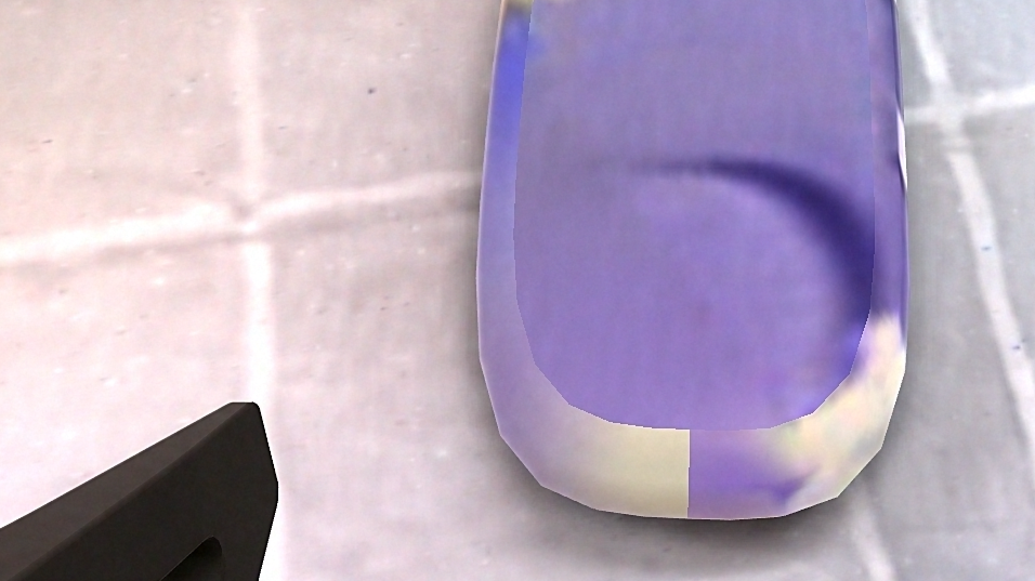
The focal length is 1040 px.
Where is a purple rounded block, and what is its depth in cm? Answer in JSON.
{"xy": [722, 199], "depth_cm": 17.0}
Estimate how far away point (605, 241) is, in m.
0.17
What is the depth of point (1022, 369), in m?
0.19
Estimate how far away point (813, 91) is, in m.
0.17
